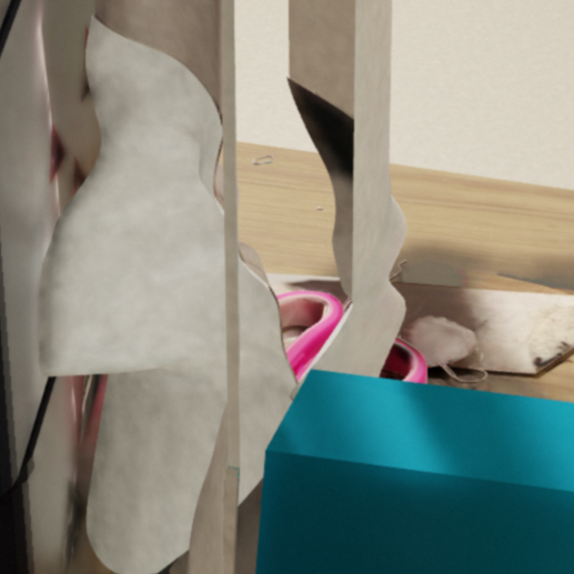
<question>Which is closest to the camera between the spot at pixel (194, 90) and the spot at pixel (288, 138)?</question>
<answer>spot at pixel (194, 90)</answer>
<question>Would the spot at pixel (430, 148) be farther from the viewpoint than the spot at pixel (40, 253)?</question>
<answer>yes</answer>
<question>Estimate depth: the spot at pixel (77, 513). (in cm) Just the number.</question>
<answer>99.9</answer>
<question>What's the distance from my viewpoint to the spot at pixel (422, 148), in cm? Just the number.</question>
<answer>261.6</answer>
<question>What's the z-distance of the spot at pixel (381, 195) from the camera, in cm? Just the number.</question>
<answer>81.6</answer>
